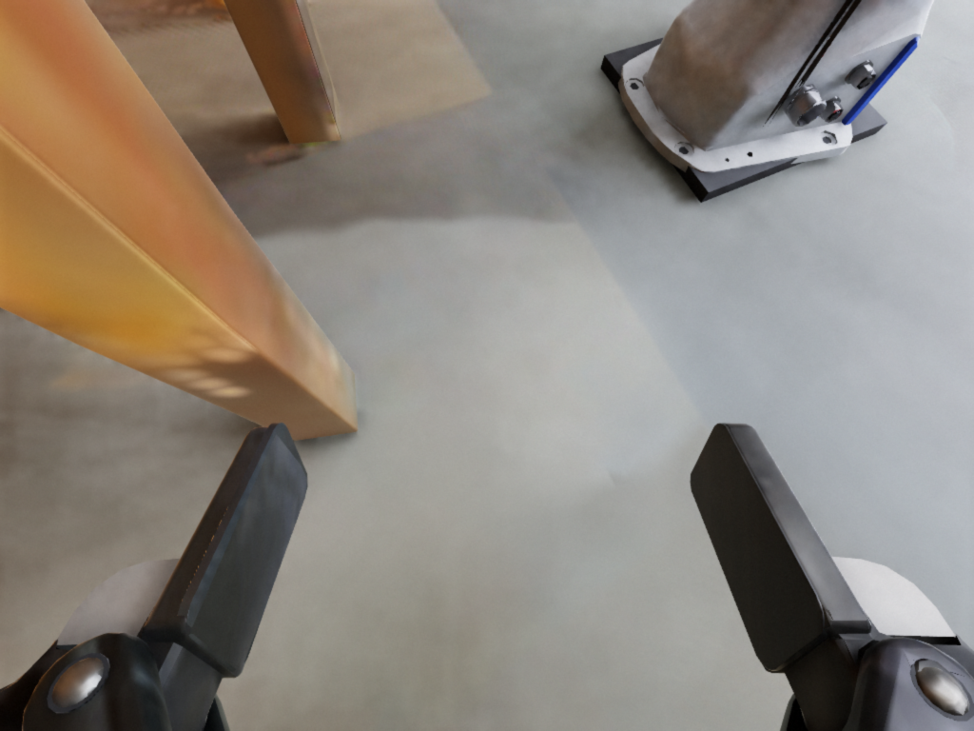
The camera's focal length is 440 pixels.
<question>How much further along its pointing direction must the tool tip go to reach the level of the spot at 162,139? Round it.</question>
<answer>Approx. 4 cm.</answer>
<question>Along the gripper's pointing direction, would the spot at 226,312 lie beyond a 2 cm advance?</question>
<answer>Yep.</answer>
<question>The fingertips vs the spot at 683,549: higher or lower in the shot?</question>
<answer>Higher.</answer>
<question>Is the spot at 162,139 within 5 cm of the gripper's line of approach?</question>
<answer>Nope.</answer>
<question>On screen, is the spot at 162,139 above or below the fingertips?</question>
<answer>Above.</answer>
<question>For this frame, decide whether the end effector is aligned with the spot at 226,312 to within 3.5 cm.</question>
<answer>Nope.</answer>
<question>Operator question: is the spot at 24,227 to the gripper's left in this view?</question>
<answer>Yep.</answer>
